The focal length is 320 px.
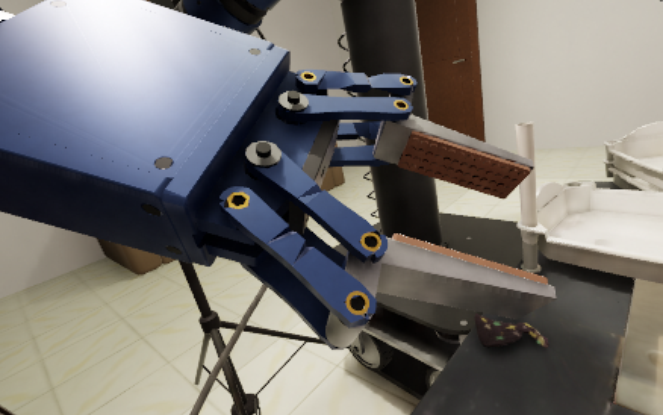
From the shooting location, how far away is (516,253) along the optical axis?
700 millimetres

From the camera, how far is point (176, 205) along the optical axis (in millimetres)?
87

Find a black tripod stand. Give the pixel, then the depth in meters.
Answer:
(247, 405), 0.810 meters

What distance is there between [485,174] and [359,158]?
0.056m

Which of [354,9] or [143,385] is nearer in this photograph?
[354,9]

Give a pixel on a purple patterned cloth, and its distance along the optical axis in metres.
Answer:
(510, 332), 0.418 metres

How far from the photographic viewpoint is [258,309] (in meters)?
1.481

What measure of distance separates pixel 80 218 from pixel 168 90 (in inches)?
1.89

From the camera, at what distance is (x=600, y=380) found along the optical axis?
33.6 centimetres

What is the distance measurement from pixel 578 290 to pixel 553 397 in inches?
9.03

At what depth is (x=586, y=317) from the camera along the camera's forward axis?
426 mm

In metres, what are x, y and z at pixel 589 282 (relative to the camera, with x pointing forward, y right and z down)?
(0.492, 0.438, 0.127)

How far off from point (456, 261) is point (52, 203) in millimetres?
122

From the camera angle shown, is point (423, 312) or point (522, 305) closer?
point (522, 305)

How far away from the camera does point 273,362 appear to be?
1.129 m

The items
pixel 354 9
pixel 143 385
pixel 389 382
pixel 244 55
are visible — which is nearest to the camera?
pixel 244 55

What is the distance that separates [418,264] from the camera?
93 mm

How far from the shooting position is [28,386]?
4.476ft

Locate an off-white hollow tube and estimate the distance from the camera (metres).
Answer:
(521, 140), 0.495 metres

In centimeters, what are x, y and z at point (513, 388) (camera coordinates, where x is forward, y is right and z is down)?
(35.8, 22.1, 21.7)
